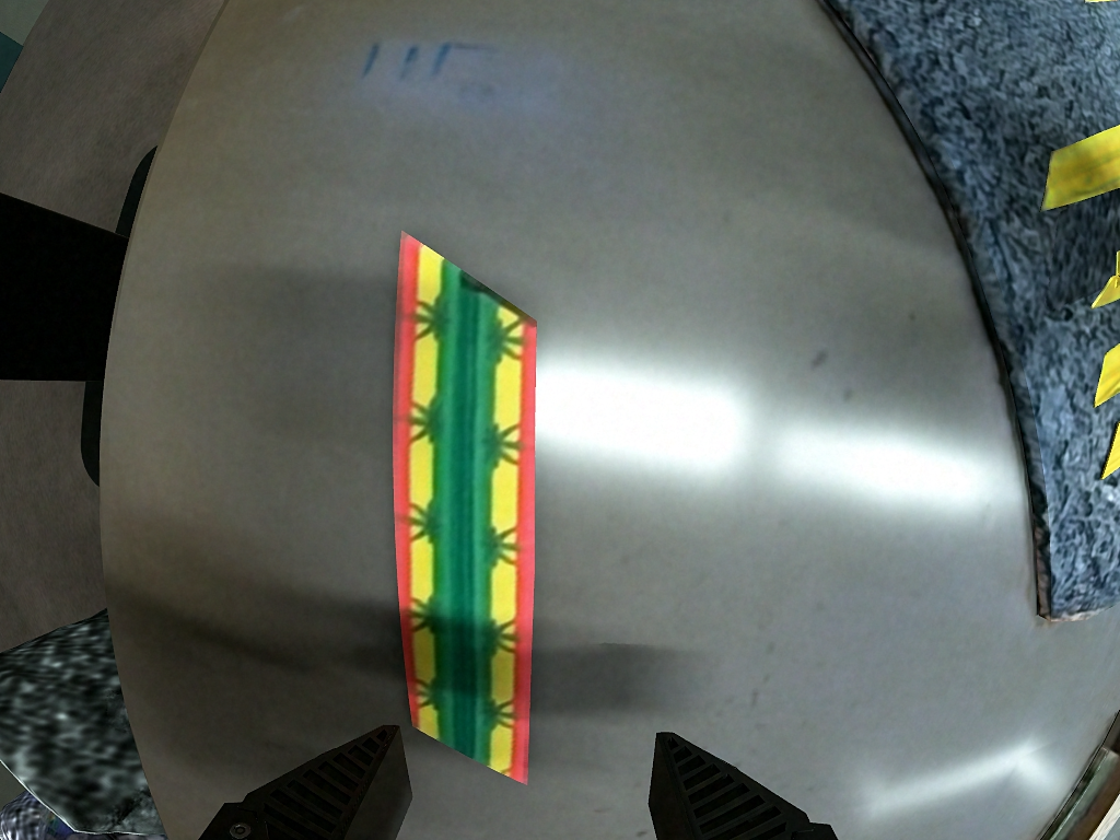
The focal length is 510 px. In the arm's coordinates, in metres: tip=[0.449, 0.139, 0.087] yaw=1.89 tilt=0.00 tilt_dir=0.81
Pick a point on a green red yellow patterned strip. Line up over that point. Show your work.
Green red yellow patterned strip: pixel (458, 342)
Going straight down, the gripper lands at: (535, 672)
Gap right in the picture ≈ -0.024 m
Gap up in the picture ≈ 0.114 m
Picture right, in the arm's axes = (cos(yaw), sin(yaw)) = (cos(1.89), sin(1.89)) = (-0.314, 0.949)
Picture up, in the arm's axes = (-sin(yaw), cos(yaw)) = (-0.949, -0.314)
Move = gap right × picture right + gap up × picture up = -0.024 × (-0.314, 0.949) + 0.114 × (-0.949, -0.314) = (-0.101, -0.059) m
Target = tip + move = (0.449, 0.139) + (-0.101, -0.059) = (0.348, 0.080) m
Length of the move = √((-0.101)² + (-0.059)²) = 0.117 m
Lined up before the move (within 0.02 m)? 0.117 ≥ 0.02, so no
